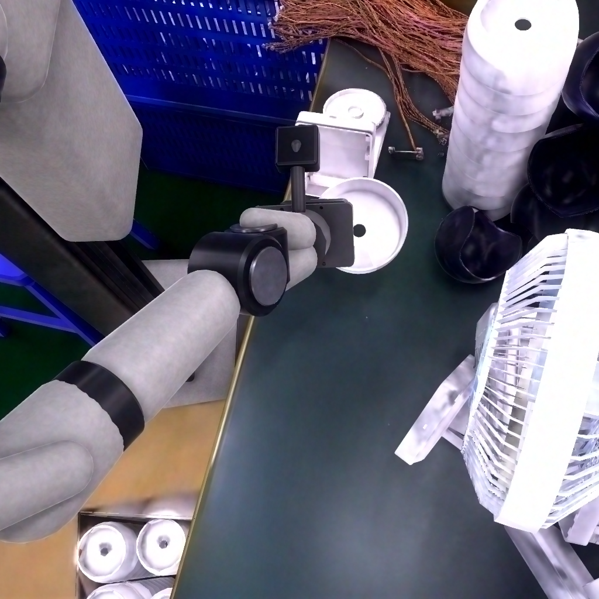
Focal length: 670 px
more distant of pixel <107, 565> / the stacked cup seen at <498, 50>: pixel <107, 565>
more distant of the blue plastic crate seen at <249, 109> / the dark dome cover seen at <473, 249>: blue plastic crate
more distant of the white fan seen at <555, 416> / pixel <257, 489>: pixel <257, 489>
more distant of pixel <543, 210> / pixel <249, 21>: pixel <249, 21>
